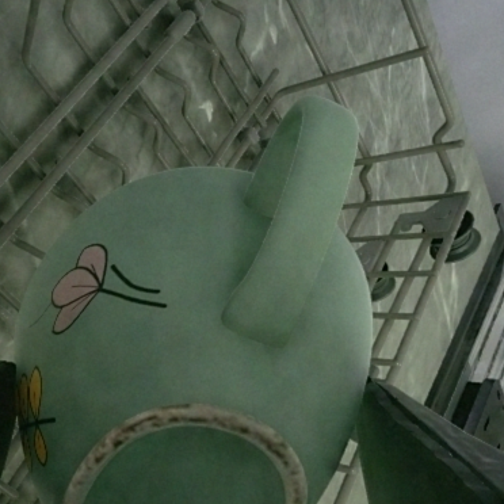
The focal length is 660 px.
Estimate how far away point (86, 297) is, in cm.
12.5
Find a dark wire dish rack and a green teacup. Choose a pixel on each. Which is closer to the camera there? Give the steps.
Dark wire dish rack: at (449, 241), depth ~ 34.8 cm
Green teacup: at (217, 415), depth ~ 10.4 cm
Compare the depths: 10.4 < 34.8
Closer: green teacup
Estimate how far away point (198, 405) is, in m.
0.104
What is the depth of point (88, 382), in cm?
11.5
